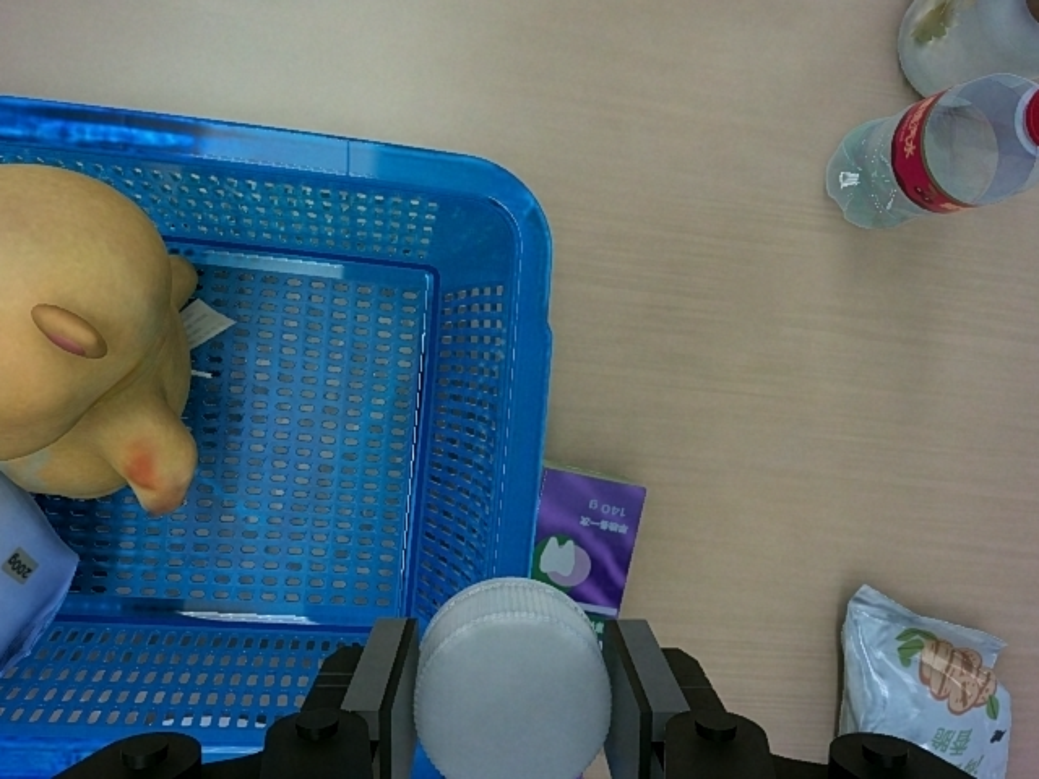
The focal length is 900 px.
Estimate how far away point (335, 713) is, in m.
0.109
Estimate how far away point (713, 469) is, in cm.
51.8
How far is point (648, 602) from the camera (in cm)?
51.7
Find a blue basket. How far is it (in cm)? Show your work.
Pixel: (474, 202)
Edge pixels: (275, 128), (275, 715)
Size in the image = 715 - 128 = 587 px
Actual size ≈ 26.3 cm
Depth = focal length * actual size / size in the image = 900 * 26.3 / 587 = 40.3 cm
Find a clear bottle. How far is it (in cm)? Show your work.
Pixel: (945, 151)
Edge pixels: (923, 99), (951, 212)
Size in the image = sqrt((951 - 923)^2 + (212 - 99)^2) = 116 px
Actual size ≈ 5.5 cm
Depth = focal length * actual size / size in the image = 900 * 5.5 / 116 = 42.7 cm
